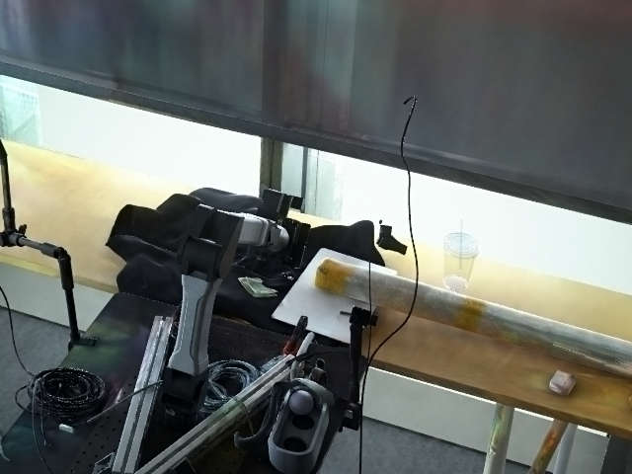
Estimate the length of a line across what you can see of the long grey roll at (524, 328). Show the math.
True span: about 7.3 cm
Edges: (520, 345), (529, 314)
Apparent span = sqrt((529 - 520)^2 + (345 - 314)^2) = 32 px
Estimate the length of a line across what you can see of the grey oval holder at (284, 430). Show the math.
True span: about 17.5 cm
Edges: (269, 460), (312, 381)
Apparent span = sqrt((312 - 269)^2 + (460 - 381)^2) = 90 px
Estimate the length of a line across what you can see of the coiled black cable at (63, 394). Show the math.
True span: about 16.0 cm
Edges: (29, 381), (102, 409)
Apparent span = sqrt((102 - 29)^2 + (409 - 381)^2) = 78 px
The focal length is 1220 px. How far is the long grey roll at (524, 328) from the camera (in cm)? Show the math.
Distance from the camera = focal length * true span / apparent span = 1220 * 7.3 / 32 = 278.3 cm
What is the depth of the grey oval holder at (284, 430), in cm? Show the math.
Distance from the camera = focal length * true span / apparent span = 1220 * 17.5 / 90 = 237.2 cm
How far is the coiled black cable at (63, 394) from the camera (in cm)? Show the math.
Distance from the camera = focal length * true span / apparent span = 1220 * 16.0 / 78 = 250.3 cm
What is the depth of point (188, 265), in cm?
227.1
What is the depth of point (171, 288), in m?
2.79
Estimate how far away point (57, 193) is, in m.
3.12
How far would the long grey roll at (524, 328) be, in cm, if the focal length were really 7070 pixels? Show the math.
Distance from the camera = focal length * true span / apparent span = 7070 * 7.3 / 32 = 1612.8 cm
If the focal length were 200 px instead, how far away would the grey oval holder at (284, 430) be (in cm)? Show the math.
Distance from the camera = focal length * true span / apparent span = 200 * 17.5 / 90 = 38.9 cm
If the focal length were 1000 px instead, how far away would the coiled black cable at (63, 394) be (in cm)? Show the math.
Distance from the camera = focal length * true span / apparent span = 1000 * 16.0 / 78 = 205.1 cm
